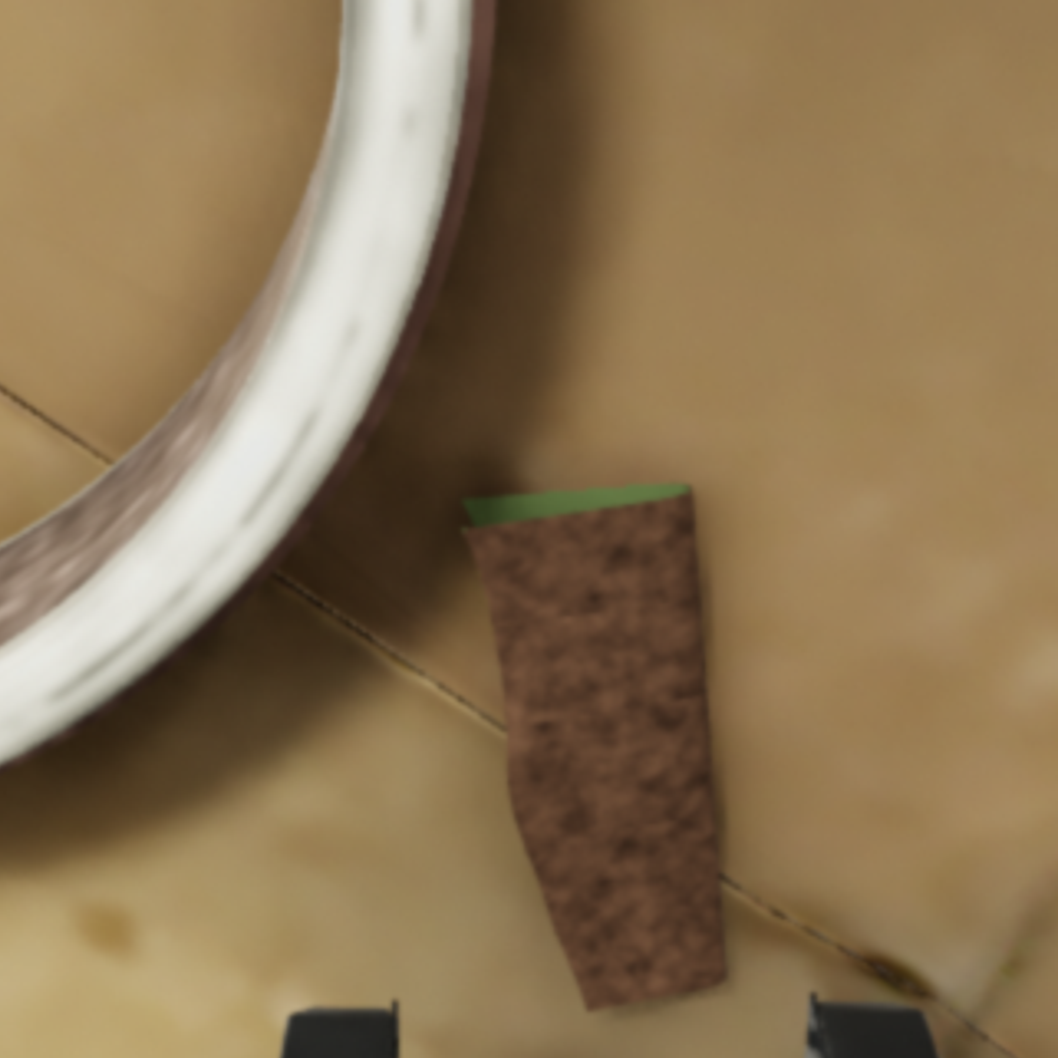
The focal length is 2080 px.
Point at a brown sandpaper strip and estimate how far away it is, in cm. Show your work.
Pixel: (604, 782)
Edges: (508, 756), (711, 740)
Size in pixels = √((711 - 508)² + (756 - 740)²) = 204 px
Actual size ≈ 1.9 cm
Depth = focal length · actual size / size in pixels = 2080 · 1.9 / 204 = 19.4 cm
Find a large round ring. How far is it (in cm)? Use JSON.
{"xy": [380, 196], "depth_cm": 14.5}
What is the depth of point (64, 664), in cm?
16.5
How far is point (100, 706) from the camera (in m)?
0.17
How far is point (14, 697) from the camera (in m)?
0.17
